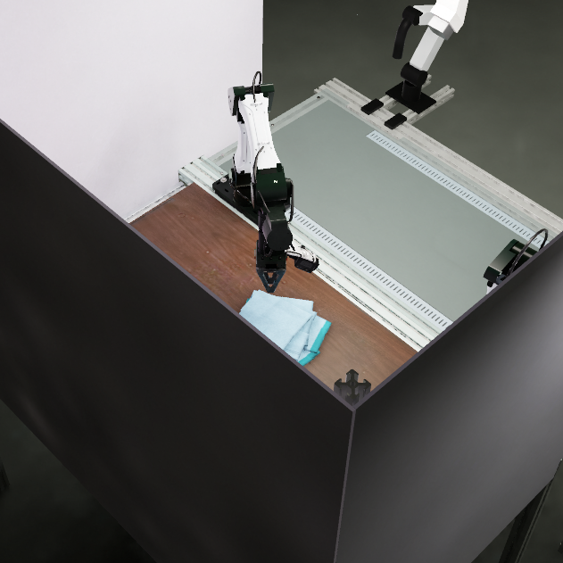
[request] Tell me the distance from the viewpoint to the point at (398, 476).
A) 0.9 metres
B) 1.4 metres
[reply] B
[request] Depth to the point at (508, 529), please.
A) 2.9 metres
B) 4.6 metres
C) 1.8 metres
[reply] A
[request] What distance separates the point at (58, 322) from the camera?
A) 0.8 metres
B) 2.4 metres
C) 1.2 metres
D) 1.7 metres
[reply] D
[request] Is the point at (27, 204) out past 1.2 metres from the camera?
A) No
B) Yes
[reply] B
